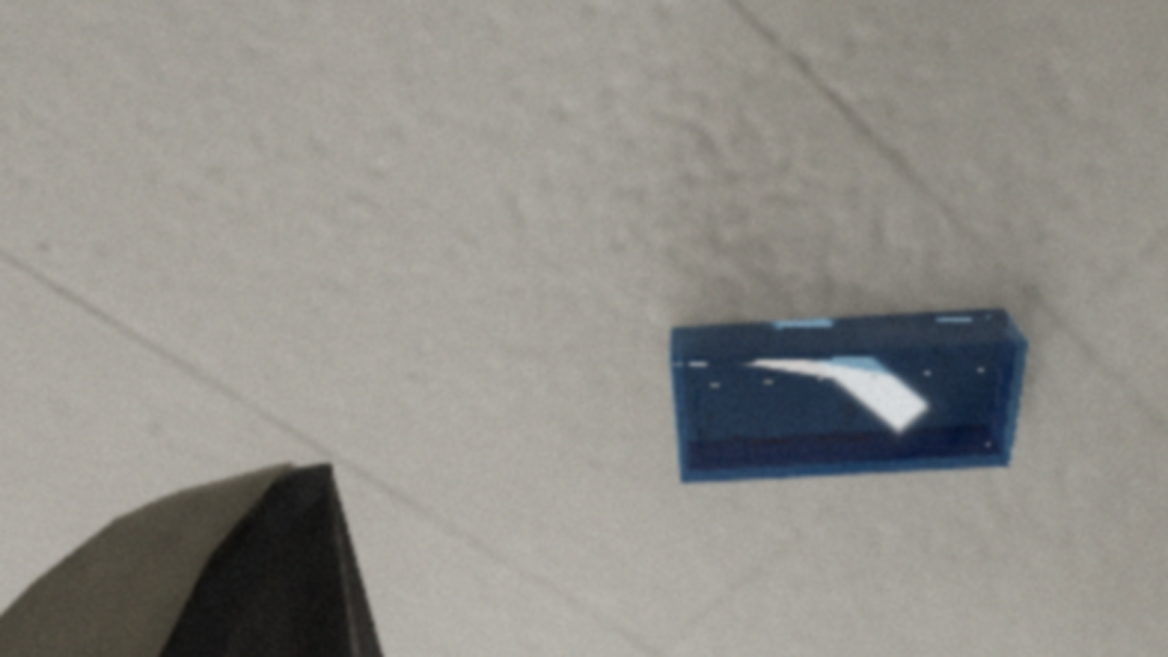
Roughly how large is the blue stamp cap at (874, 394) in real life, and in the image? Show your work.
Actual size ≈ 4.8 cm
Edge pixels: (671, 405), (1022, 386)
Size in pixels = √((1022 − 671)² + (405 − 386)²) = 352 px
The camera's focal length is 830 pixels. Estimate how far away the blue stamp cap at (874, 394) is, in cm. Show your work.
Depth = focal length × actual size ÷ size in pixels = 830 × 4.8 ÷ 352 = 11.3 cm
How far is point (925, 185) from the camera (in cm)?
11.1
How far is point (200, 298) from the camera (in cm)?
11.8
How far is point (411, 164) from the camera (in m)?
0.109
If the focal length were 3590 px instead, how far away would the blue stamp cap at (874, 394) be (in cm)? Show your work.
Depth = focal length × actual size ÷ size in pixels = 3590 × 4.8 ÷ 352 = 49.0 cm
